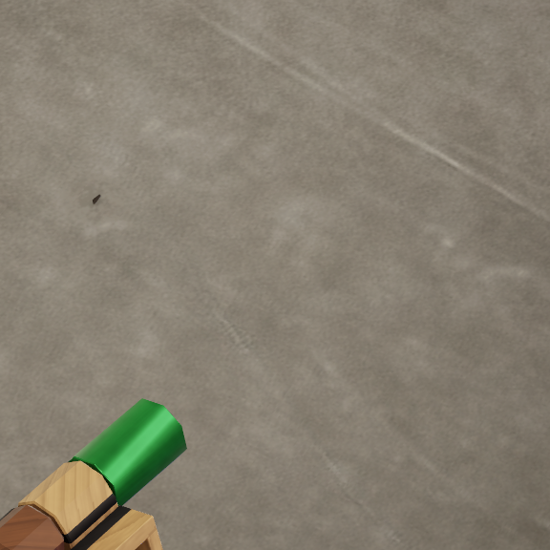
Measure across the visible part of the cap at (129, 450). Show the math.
Actual span ≈ 1.5 cm
Opposite edges: (108, 426), (154, 478)
Span in the image = √((154 - 108)² + (478 - 426)²) = 69 px
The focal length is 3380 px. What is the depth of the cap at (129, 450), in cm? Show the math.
Depth = focal length × actual span / span in the image = 3380 × 1.5 / 69 = 73.5 cm
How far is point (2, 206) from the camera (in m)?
1.058
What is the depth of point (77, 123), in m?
1.086
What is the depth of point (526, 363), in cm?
101.7
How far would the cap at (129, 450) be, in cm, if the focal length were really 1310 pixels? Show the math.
Depth = focal length × actual span / span in the image = 1310 × 1.5 / 69 = 28.5 cm
